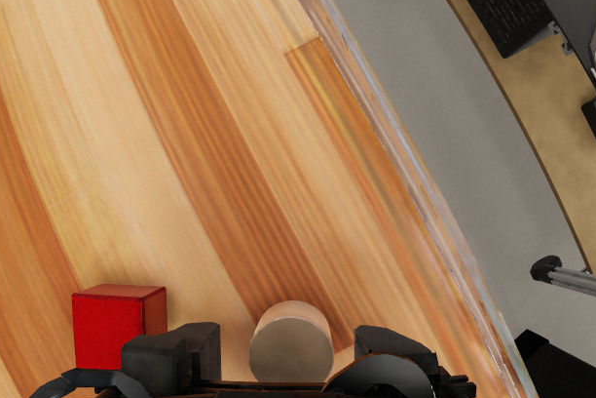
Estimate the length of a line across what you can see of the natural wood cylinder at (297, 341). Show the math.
Real size ≈ 2.7 cm
Opposite edges: (250, 341), (331, 341)
Size in the image = 331 − 250 = 81 px
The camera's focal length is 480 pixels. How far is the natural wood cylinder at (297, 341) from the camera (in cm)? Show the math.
Distance = focal length × real size / size in the image = 480 × 2.7 / 81 = 16.0 cm
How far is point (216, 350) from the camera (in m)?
0.148
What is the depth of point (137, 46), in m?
0.194
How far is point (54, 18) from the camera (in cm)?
19.6
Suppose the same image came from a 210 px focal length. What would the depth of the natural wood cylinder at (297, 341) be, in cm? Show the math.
Distance = focal length × real size / size in the image = 210 × 2.7 / 81 = 7.0 cm
